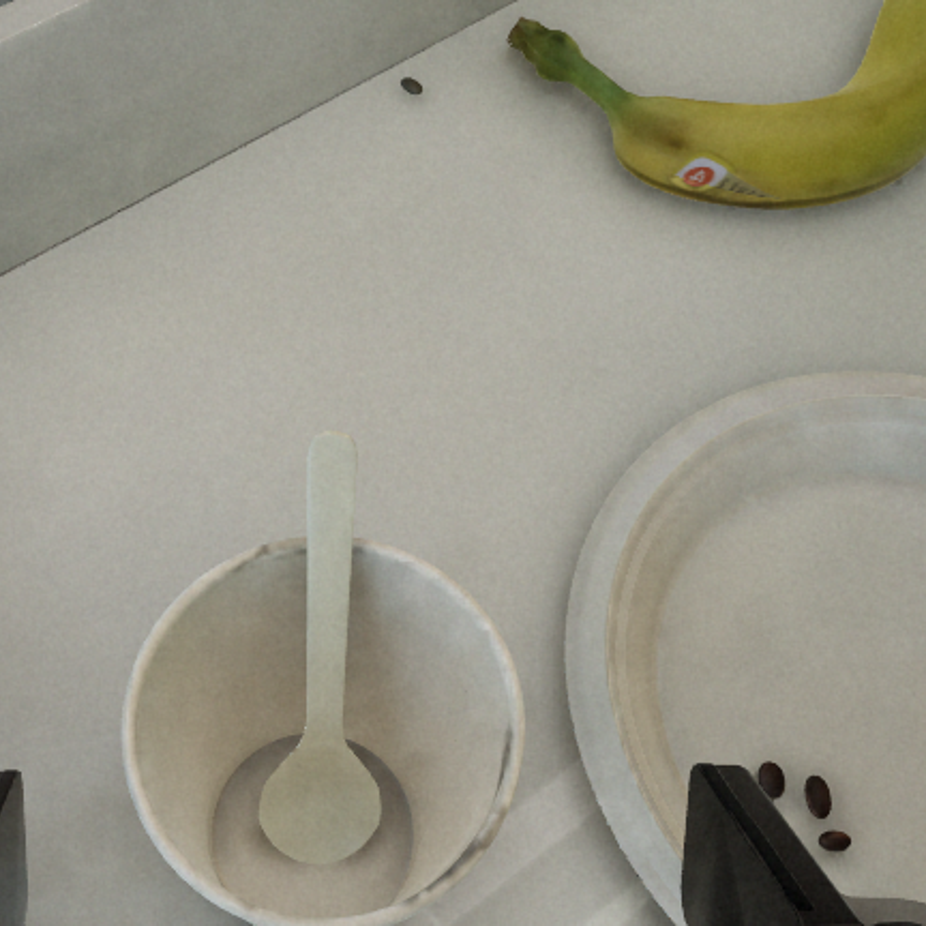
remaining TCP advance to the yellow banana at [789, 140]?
0.329 m along the approach axis.
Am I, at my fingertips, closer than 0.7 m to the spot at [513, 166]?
Yes
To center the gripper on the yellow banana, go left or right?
I'd say right.
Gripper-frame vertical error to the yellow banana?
That's 0.092 m up, gripper frame.
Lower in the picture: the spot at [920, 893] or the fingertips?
In the picture, the spot at [920, 893] appears lower than the fingertips.
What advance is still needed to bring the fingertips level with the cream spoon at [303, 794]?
Around 0.167 m to go.
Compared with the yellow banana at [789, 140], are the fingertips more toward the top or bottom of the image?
The fingertips are closer to the bottom edge than the yellow banana at [789, 140].
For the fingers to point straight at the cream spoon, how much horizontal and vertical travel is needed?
Go 0.005 m to the left and 0.089 m down.
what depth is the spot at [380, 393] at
Somewhere near 0.459 m.
